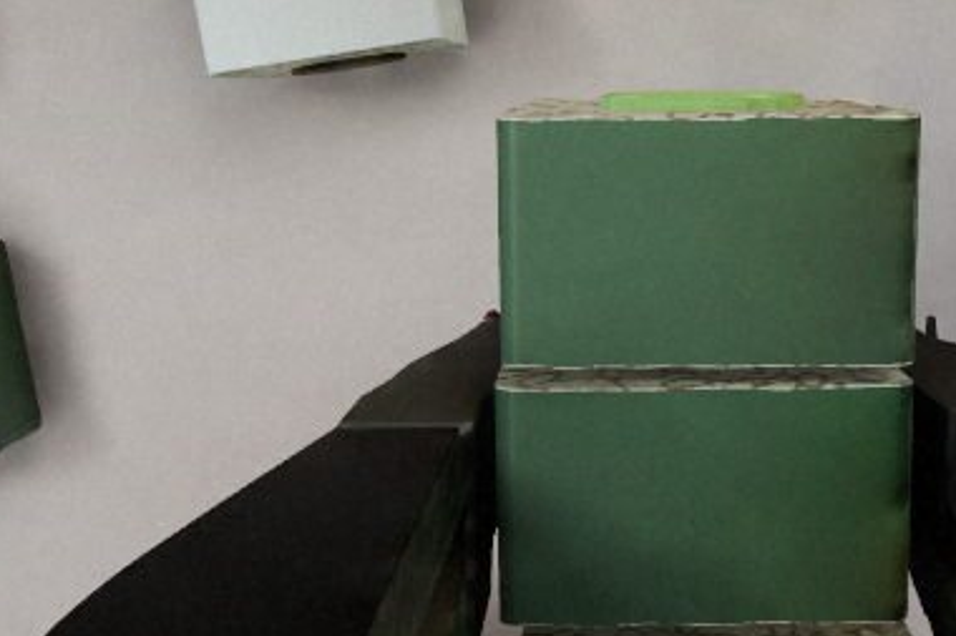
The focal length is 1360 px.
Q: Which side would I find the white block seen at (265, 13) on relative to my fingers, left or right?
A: left
